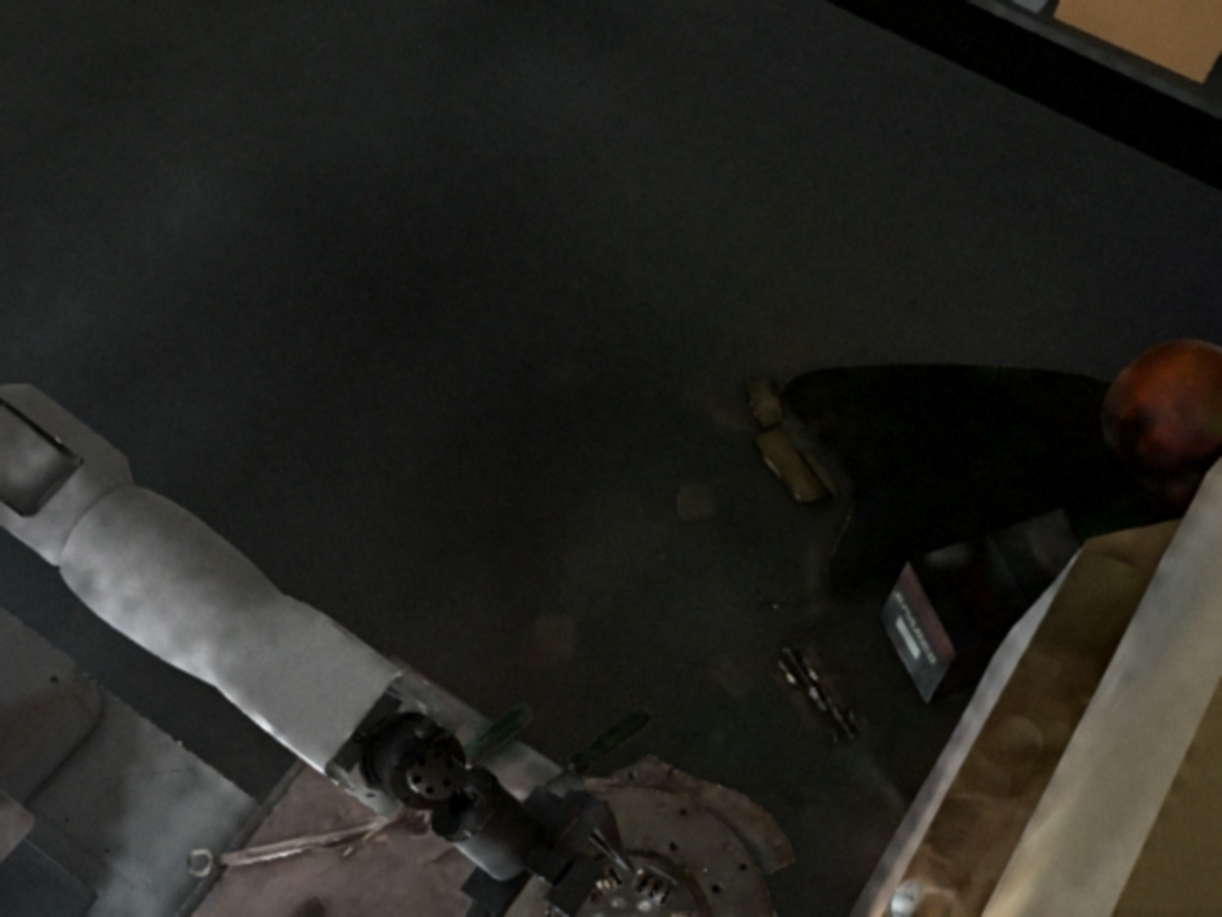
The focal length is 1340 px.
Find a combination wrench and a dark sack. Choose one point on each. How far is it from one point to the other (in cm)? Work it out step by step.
Combination wrench: at (281, 847), depth ≈ 147.8 cm
Dark sack: at (1039, 453), depth ≈ 209.1 cm
Gap in the image plane ≈ 111.6 cm
Depth gap = 209.1 − 147.8 = 61.3 cm
Distance = √(gap in the image plane² + depth gap²) = √(111.6² + 61.3²) = 127.3 cm
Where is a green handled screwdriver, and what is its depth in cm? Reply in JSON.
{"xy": [503, 734], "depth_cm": 153.9}
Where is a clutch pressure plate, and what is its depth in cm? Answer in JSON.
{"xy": [758, 826], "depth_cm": 143.4}
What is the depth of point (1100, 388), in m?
2.13
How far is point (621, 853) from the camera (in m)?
1.09
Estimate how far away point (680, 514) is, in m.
2.10
